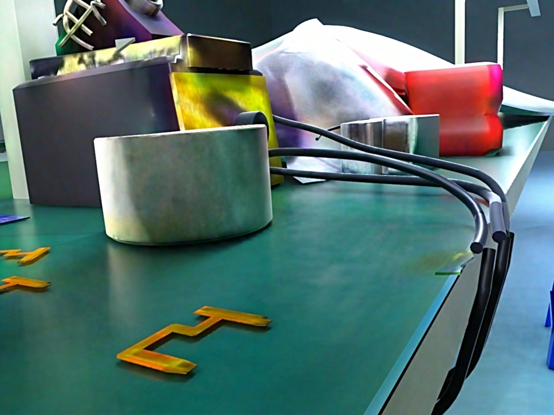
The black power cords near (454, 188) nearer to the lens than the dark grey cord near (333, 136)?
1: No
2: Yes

2

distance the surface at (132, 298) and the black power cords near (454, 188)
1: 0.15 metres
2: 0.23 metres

1

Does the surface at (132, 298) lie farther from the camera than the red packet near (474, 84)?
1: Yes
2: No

2

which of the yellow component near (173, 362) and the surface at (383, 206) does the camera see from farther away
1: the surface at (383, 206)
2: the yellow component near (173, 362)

1

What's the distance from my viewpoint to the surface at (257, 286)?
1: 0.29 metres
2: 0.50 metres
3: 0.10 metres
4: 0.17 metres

4

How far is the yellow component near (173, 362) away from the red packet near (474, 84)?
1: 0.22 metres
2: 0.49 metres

2

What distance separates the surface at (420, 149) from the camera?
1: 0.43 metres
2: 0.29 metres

1

